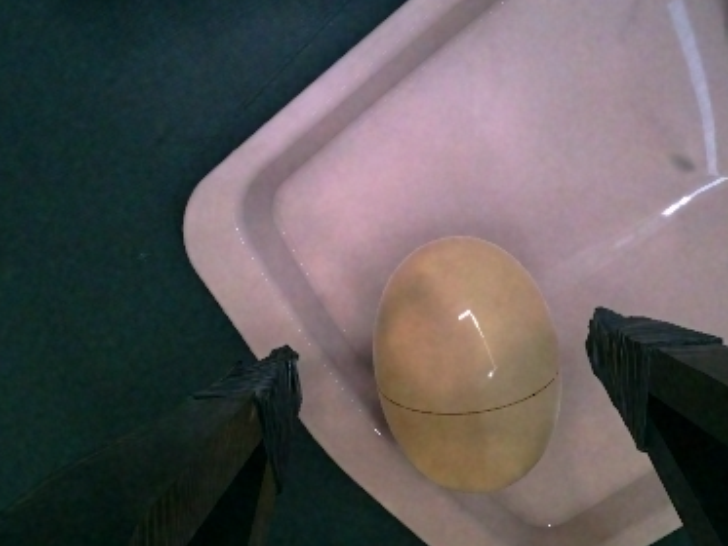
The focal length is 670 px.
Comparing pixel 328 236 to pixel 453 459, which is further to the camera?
pixel 328 236

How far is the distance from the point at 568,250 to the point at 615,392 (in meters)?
0.047

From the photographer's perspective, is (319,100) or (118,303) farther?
(118,303)

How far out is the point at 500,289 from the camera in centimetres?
13.7

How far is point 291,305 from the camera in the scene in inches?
6.62

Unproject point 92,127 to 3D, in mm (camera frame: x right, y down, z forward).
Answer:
(-67, -36, 169)

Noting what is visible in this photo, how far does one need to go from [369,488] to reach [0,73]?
0.459 ft

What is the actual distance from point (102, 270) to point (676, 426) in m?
0.141

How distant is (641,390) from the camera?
12.1cm

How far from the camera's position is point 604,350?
137 millimetres

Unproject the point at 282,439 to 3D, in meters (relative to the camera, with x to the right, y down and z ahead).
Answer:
(-0.016, 0.032, 0.130)

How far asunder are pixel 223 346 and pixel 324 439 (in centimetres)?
3.7

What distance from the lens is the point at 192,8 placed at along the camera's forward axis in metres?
0.160

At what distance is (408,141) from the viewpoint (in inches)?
6.45

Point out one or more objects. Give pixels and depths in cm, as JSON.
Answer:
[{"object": "egg", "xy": [483, 351], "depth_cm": 13.4}]

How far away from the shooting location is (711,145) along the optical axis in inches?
6.26

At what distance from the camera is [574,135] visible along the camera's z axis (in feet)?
0.528
